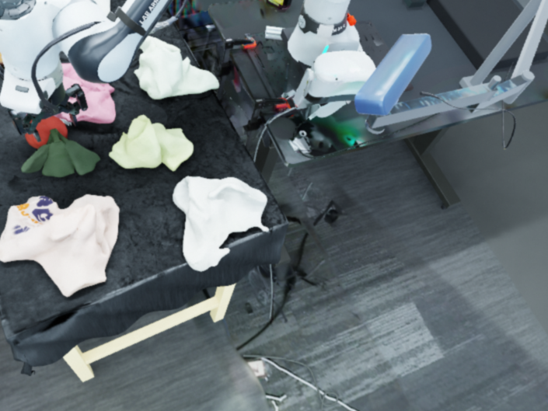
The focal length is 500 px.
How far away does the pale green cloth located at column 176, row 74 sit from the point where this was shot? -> Approximately 122.9 centimetres.
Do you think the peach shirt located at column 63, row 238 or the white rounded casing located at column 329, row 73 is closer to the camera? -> That would be the peach shirt.
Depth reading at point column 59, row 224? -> I'd say 94.9 centimetres.
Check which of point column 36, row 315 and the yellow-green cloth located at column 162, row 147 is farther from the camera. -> The more distant is the yellow-green cloth located at column 162, row 147.
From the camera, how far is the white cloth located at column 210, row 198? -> About 105.8 centimetres.
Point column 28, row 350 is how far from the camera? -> 101.3 centimetres.
